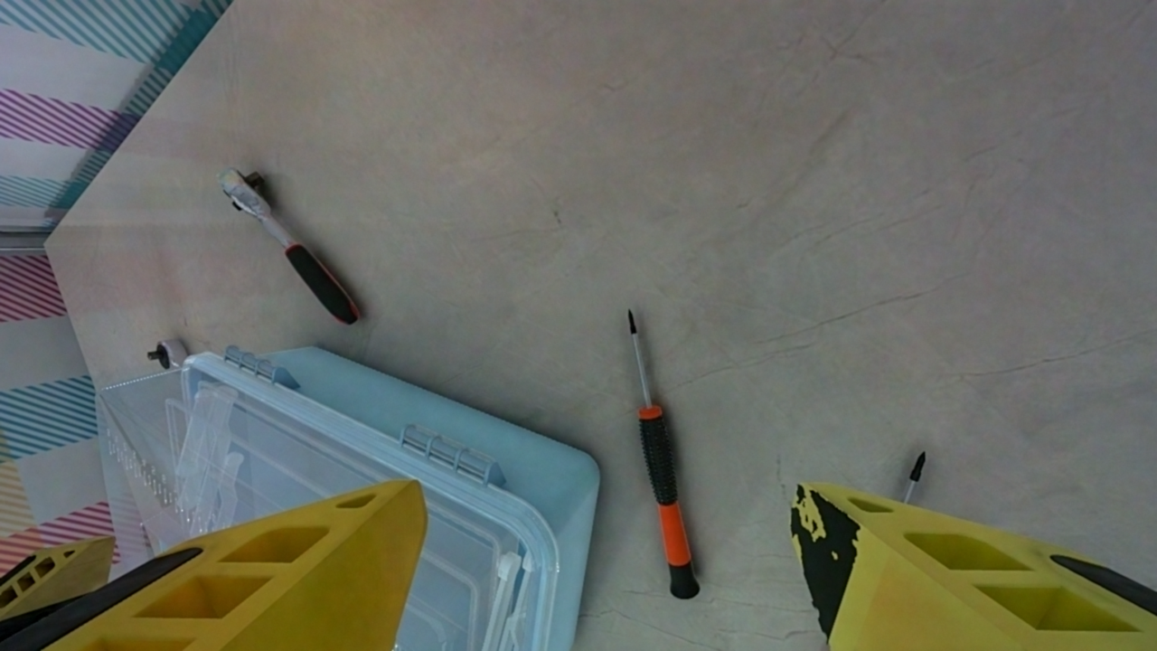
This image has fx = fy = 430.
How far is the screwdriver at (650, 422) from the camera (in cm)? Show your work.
Actual size: about 14.1 cm
Endpoints: (628, 313), (687, 599)
Size in pixels = sqrt((687 - 628)^2 + (599 - 313)^2) = 292 px
Distance from the camera = focal length * actual size / size in pixels = 430 * 14.1 / 292 = 20.8 cm
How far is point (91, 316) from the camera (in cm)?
52.8
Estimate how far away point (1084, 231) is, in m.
0.135
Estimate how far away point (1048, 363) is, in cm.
14.4
